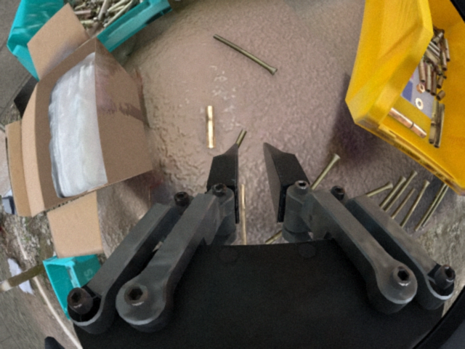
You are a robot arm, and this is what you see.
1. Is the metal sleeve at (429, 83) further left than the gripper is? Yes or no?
No.
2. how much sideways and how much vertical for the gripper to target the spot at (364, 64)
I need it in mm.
98 mm to the right, 66 mm up.
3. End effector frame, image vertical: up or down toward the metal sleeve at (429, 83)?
Up.
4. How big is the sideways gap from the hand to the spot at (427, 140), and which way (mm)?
194 mm to the right.
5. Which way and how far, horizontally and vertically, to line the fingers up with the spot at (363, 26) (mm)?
128 mm to the right, 114 mm up.
